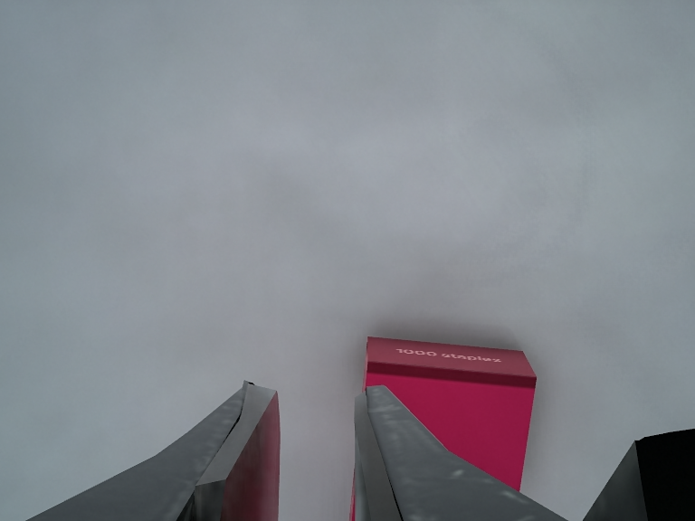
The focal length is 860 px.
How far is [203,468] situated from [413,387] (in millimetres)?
106

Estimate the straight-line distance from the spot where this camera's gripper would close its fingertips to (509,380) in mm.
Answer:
72

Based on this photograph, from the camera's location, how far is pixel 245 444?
0.083 meters

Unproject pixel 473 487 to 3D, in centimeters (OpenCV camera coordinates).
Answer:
(1.1, 1.9, 7.2)

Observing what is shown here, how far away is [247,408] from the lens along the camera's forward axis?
0.106 metres

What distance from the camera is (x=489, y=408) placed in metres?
0.183

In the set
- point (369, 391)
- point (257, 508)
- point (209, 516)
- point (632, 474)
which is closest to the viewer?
point (632, 474)

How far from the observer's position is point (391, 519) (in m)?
0.067

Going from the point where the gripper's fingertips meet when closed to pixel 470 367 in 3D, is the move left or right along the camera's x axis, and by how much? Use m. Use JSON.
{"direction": "right", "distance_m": 0.031}

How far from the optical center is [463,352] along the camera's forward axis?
7.59 inches

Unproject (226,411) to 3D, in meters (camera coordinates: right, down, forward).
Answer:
(-0.015, 0.018, 0.105)

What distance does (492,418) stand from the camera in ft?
0.602

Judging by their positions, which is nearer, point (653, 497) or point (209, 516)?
point (653, 497)

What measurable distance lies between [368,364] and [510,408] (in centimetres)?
3.1

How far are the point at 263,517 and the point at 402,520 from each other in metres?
0.044

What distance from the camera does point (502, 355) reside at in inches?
7.61

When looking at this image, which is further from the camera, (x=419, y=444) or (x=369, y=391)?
(x=369, y=391)

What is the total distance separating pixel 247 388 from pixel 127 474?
0.041 m

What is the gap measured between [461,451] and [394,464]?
0.359 ft

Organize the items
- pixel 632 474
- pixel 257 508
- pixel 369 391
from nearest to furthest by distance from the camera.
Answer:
pixel 632 474 → pixel 257 508 → pixel 369 391

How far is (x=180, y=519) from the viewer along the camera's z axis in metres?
0.067

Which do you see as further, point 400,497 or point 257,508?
point 257,508

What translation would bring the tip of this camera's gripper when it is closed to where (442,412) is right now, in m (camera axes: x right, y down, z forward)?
(0.025, 0.015, 0.062)

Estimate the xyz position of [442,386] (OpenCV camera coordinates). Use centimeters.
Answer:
(2.0, 2.7, 18.2)

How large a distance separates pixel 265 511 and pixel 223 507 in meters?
0.039

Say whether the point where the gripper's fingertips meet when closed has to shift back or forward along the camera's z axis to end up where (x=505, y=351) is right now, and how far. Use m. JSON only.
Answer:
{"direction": "forward", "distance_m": 0.075}

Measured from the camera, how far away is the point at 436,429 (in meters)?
0.184
